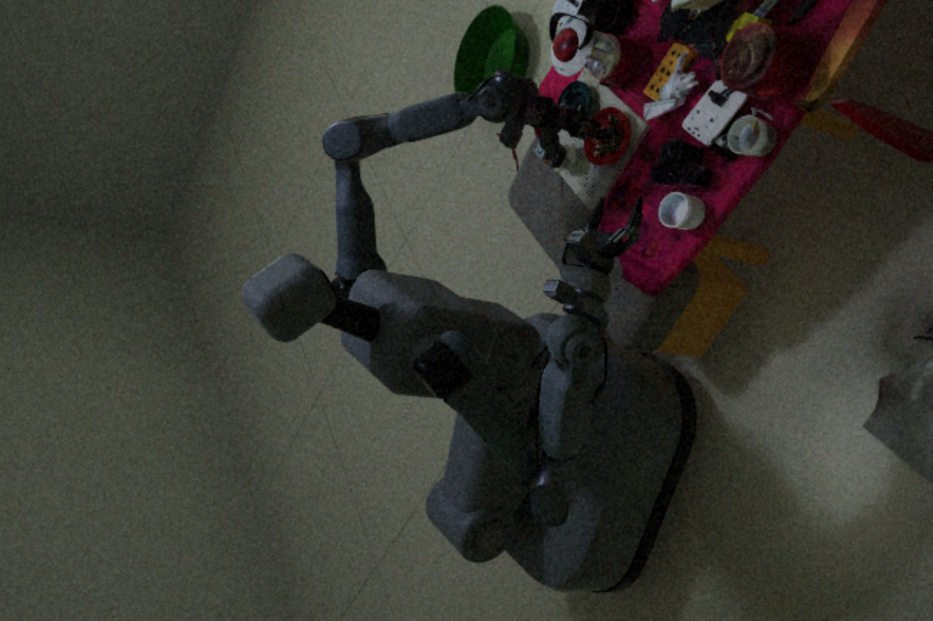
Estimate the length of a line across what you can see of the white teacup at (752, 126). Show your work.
Physical span ≈ 9.3 cm
Edges: (752, 107), (752, 156)
Apparent span = 156 - 107 = 49 px
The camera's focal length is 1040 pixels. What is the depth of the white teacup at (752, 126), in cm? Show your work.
Depth = focal length · physical span / apparent span = 1040 · 9.3 / 49 = 197.4 cm
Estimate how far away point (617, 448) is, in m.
2.333
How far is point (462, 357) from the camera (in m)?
2.017
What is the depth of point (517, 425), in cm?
206.2
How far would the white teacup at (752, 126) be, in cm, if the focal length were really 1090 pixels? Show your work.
Depth = focal length · physical span / apparent span = 1090 · 9.3 / 49 = 206.9 cm
